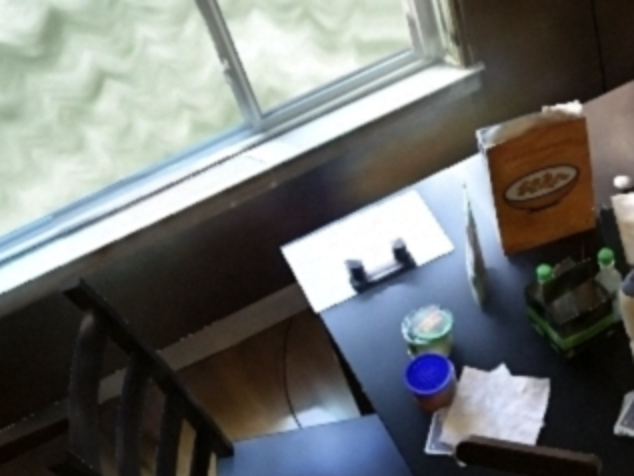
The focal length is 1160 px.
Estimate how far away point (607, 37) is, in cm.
314.0
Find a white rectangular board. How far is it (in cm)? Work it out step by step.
Location: (371, 243)
Endpoints: (299, 281), (433, 219)
Apparent size = √((433 - 299)² + (281 - 219)²) = 148 px
Real size ≈ 29.9 cm
Depth = focal length · real size / apparent size = 1160 · 29.9 / 148 = 234.4 cm
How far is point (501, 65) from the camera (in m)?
3.02
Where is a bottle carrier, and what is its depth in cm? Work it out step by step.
Location: (591, 315)
Endpoints: (534, 329), (604, 288)
Apparent size = √((604 - 534)² + (329 - 288)²) = 81 px
Real size ≈ 15.5 cm
Depth = focal length · real size / apparent size = 1160 · 15.5 / 81 = 222.0 cm
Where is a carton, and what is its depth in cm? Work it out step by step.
Location: (533, 191)
Endpoints: (488, 188), (591, 167)
Apparent size = √((591 - 488)² + (188 - 167)²) = 105 px
Real size ≈ 20.2 cm
Depth = focal length · real size / apparent size = 1160 · 20.2 / 105 = 223.2 cm
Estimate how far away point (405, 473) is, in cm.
235.4
